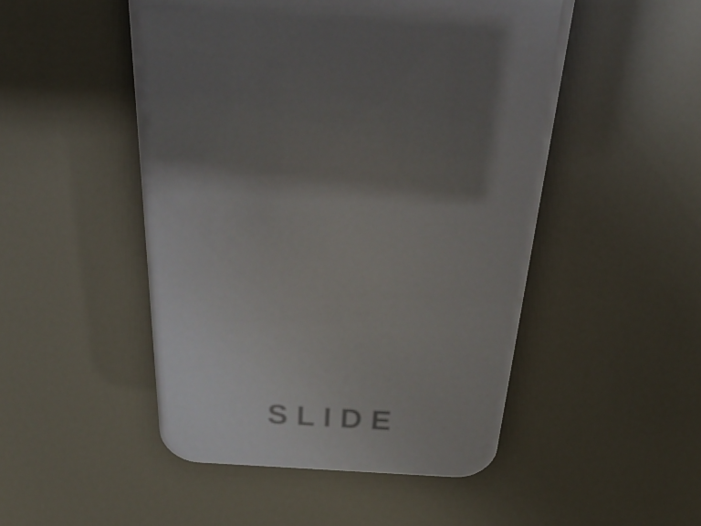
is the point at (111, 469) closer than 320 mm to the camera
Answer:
yes
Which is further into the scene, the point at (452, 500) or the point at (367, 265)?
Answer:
My answer is the point at (452, 500).
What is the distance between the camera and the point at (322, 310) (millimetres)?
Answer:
Around 122 mm.
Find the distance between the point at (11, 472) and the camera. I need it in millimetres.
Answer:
The camera is 165 mm from the point at (11, 472).
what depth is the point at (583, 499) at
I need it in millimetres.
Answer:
Looks like 164 mm.
